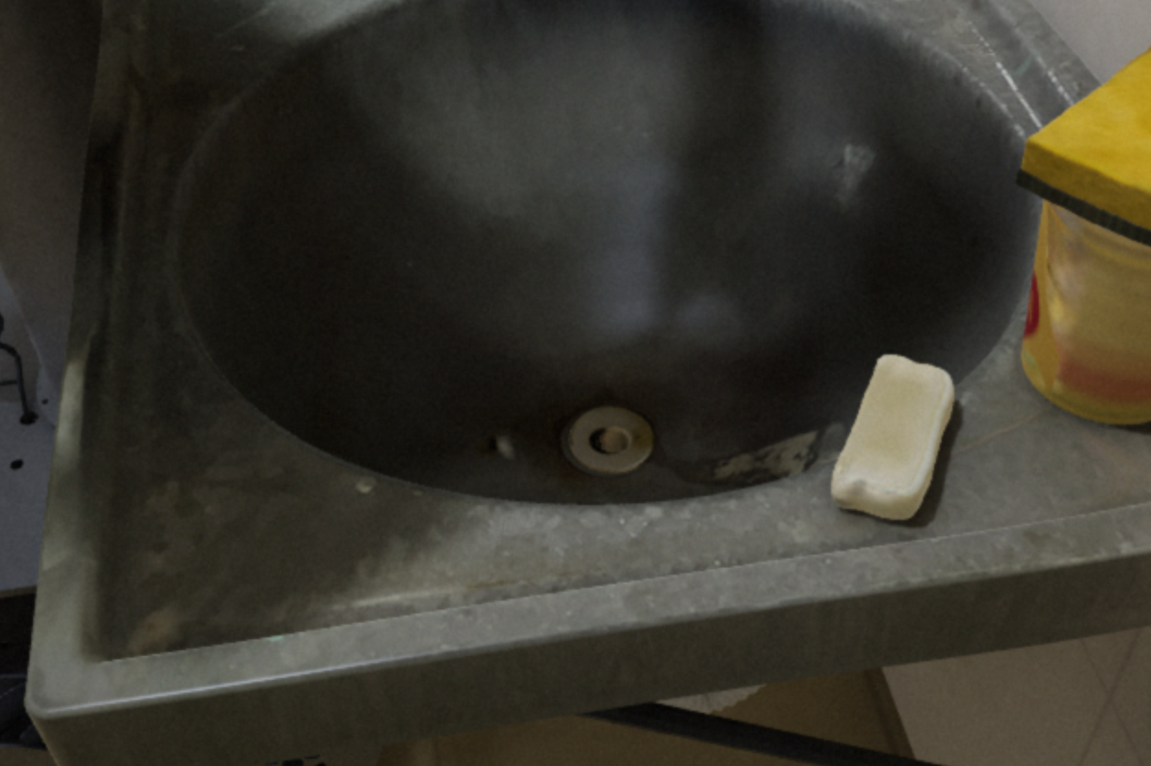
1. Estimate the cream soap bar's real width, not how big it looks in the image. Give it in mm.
38 mm
